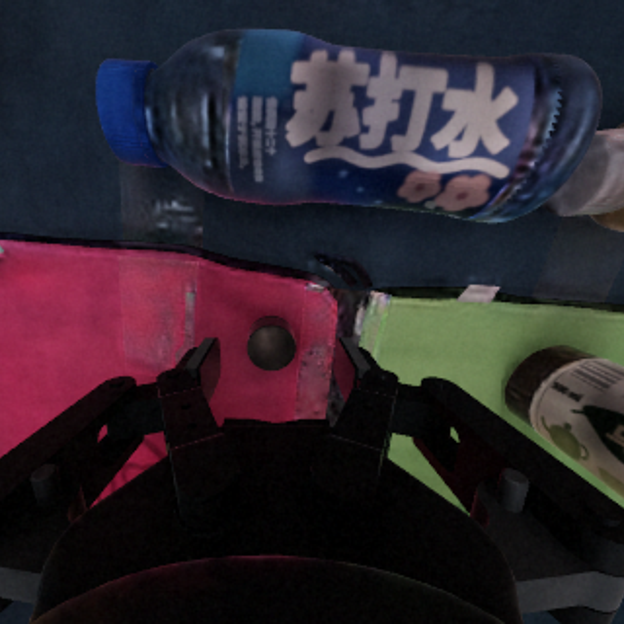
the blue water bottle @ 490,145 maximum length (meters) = 0.180
